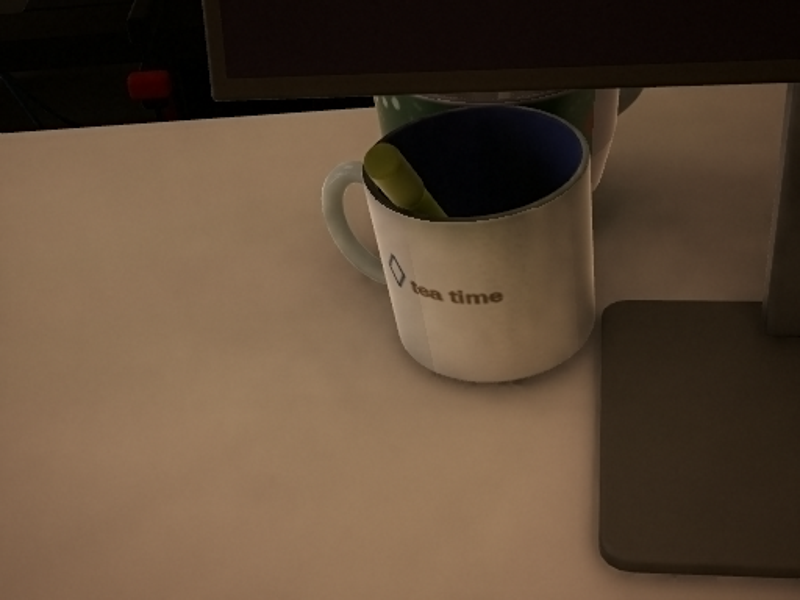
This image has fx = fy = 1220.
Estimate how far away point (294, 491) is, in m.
0.523
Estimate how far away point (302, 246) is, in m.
0.673
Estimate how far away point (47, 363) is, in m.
0.607
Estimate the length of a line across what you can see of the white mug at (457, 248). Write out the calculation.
Actual size: about 13.0 cm
Edges: (453, 109), (462, 379)
Size in pixels = sqrt((462 - 453)^2 + (379 - 109)^2) = 270 px
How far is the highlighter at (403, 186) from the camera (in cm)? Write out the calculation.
Actual size: about 1.5 cm
Edges: (389, 197), (418, 175)
Size in pixels = sqrt((418 - 389)^2 + (197 - 175)^2) = 36 px
Depth = focal length * actual size / size in pixels = 1220 * 1.5 / 36 = 50.8 cm
